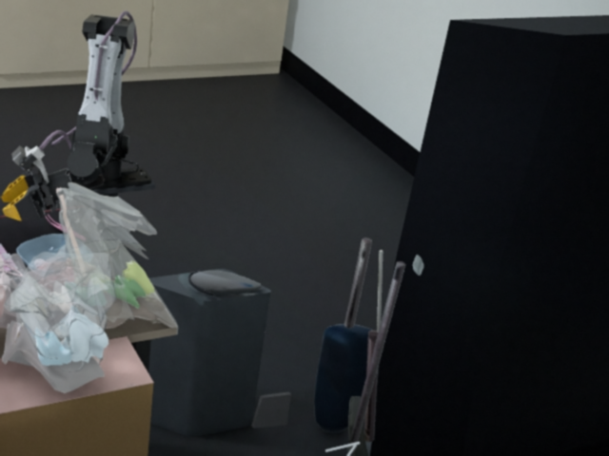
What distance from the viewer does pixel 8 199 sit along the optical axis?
6.707 ft

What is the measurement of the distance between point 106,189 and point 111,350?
0.610 m

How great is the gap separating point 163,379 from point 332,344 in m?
0.424

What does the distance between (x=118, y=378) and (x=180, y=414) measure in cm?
78.5

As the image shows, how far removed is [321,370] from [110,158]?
0.800 meters

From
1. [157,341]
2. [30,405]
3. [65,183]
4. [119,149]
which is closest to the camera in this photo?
[30,405]

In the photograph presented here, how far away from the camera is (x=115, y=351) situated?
180.0 cm

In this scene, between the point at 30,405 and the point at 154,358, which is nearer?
the point at 30,405

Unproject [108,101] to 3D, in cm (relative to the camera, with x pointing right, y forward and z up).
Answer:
(-39.9, 205.4, 25.9)

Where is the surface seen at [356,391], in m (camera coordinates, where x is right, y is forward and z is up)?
(0.130, 2.529, -0.413)

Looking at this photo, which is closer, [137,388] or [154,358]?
[137,388]

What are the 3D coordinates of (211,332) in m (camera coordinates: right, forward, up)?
(-0.219, 2.370, -0.246)

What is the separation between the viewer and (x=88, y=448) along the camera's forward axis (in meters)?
1.743

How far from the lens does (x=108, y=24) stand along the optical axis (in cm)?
210.8

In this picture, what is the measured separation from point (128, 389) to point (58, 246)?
0.467m

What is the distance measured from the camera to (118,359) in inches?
70.05

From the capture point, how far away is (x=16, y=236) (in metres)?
2.092

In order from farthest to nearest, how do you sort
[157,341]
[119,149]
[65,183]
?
[157,341], [119,149], [65,183]

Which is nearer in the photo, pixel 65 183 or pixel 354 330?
pixel 65 183

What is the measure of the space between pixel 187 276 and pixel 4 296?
74.7 centimetres

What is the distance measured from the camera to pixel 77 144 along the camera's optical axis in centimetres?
195.2

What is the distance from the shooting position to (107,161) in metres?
2.005

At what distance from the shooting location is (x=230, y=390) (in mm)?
2491
